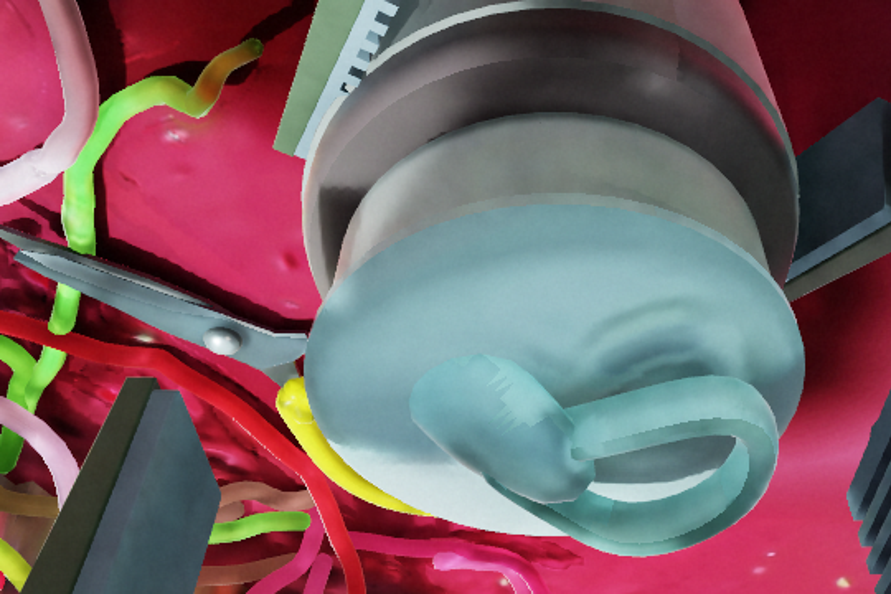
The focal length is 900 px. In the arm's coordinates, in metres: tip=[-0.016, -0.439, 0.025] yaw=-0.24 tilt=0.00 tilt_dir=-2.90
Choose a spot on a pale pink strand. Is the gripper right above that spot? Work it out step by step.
Pale pink strand: at (63, 40)
Going straight down, the gripper lands at: (539, 422)
Gap right in the image ≈ -0.093 m
Gap up in the image ≈ 0.008 m
Image right, in the arm's axes = (cos(yaw), sin(yaw)) = (cos(-0.24), sin(-0.24)) = (0.971, -0.238)
Image up, in the arm's axes = (-sin(yaw), cos(yaw)) = (0.238, 0.971)
Move = gap right × image right + gap up × image up = -0.093 × (0.971, -0.238) + 0.008 × (0.238, 0.971) = (-0.088, 0.030) m
New position = tip + move = (-0.016, -0.439) + (-0.088, 0.030) = (-0.104, -0.409) m
Distance to move = √((-0.088)² + 0.030²) = 0.093 m
Lined up (within 0.02 m)? 0.093 ≥ 0.02, so no
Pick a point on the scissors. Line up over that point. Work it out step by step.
Scissors: at (104, 279)
Going straight down, the gripper lands at: (539, 422)
Gap right in the image ≈ -0.107 m
Gap up in the image ≈ -0.057 m, ignoring height (the point only appears above the landing spot because of the viewpoint)
Image right, in the arm's axes = (cos(yaw), sin(yaw)) = (cos(-0.24), sin(-0.24)) = (0.971, -0.238)
Image up, in the arm's axes = (-sin(yaw), cos(yaw)) = (0.238, 0.971)
Move = gap right × image right + gap up × image up = -0.107 × (0.971, -0.238) + (-0.057) × (0.238, 0.971) = (-0.117, -0.030) m
New position = tip + move = (-0.016, -0.439) + (-0.117, -0.030) = (-0.133, -0.469) m
Distance to move = √((-0.117)² + (-0.030)²) = 0.121 m
Lined up before moving (within 0.02 m)? 0.121 ≥ 0.02, so no
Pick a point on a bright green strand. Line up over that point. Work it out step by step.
Bright green strand: at (225, 63)
Going straight down, the gripper lands at: (539, 422)
Gap right in the image ≈ -0.061 m
Gap up in the image ≈ 0.005 m
Image right, in the arm's axes = (cos(yaw), sin(yaw)) = (cos(-0.24), sin(-0.24)) = (0.971, -0.238)
Image up, in the arm's axes = (-sin(yaw), cos(yaw)) = (0.238, 0.971)
Move = gap right × image right + gap up × image up = -0.061 × (0.971, -0.238) + 0.005 × (0.238, 0.971) = (-0.058, 0.019) m
New position = tip + move = (-0.016, -0.439) + (-0.058, 0.019) = (-0.074, -0.420) m
Distance to move = √((-0.058)² + 0.019²) = 0.061 m
Lined up before moving (within 0.02 m)? 0.061 ≥ 0.02, so no
